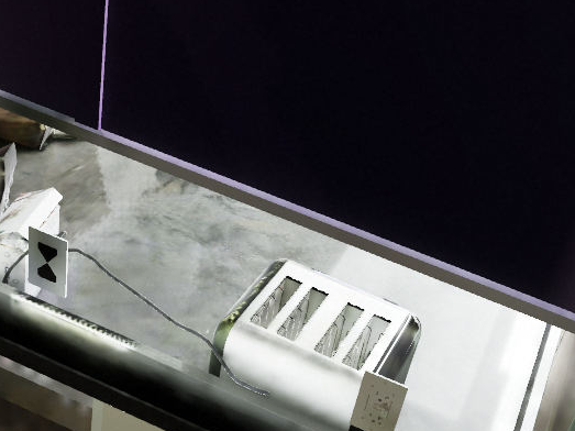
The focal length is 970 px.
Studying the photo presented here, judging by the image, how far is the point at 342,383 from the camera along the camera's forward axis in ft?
4.720

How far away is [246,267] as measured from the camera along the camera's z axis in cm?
190.2

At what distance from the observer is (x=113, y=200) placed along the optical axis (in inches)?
79.01

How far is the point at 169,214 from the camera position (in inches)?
78.70

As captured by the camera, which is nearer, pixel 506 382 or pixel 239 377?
pixel 239 377

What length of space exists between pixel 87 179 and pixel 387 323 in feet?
2.626

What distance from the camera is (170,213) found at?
2.003m

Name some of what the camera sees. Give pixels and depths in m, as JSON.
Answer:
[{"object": "outlet", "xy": [44, 261], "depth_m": 1.501}]

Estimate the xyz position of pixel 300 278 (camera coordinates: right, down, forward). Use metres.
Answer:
(0.022, 0.105, 1.605)

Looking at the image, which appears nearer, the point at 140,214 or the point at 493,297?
the point at 493,297

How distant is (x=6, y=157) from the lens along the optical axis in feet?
5.262

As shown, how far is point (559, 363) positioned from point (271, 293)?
635 millimetres

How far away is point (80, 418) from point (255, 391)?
123.0 cm

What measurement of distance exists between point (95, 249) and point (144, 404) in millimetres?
406

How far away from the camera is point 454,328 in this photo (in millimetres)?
1857

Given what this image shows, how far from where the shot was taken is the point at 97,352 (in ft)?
5.145

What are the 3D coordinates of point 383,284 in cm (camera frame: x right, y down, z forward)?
(19.1, 13.7, 193.0)

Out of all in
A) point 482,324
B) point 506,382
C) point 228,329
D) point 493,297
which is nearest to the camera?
point 493,297
